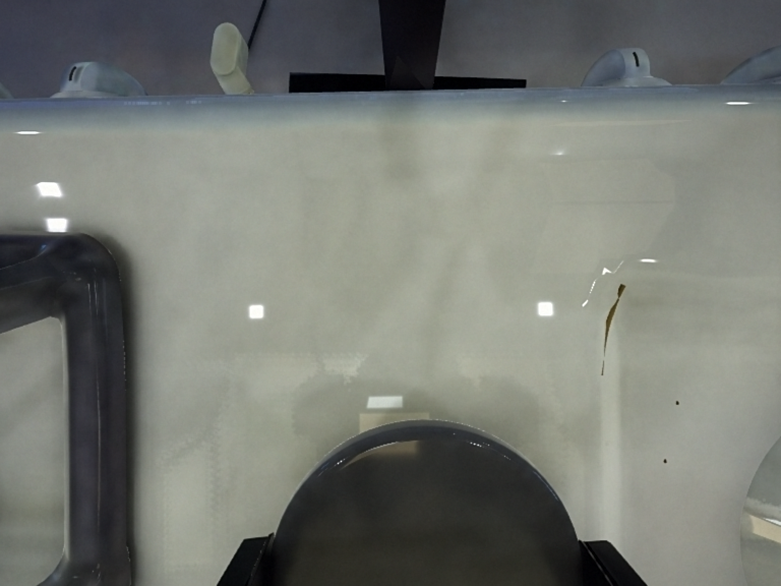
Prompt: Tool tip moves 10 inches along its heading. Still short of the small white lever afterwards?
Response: no

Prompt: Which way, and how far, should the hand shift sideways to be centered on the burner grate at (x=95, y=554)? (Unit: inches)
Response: 4.0 inches to the left, roughly.

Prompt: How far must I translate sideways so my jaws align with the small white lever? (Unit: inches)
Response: Something like 4.1 inches to the left.

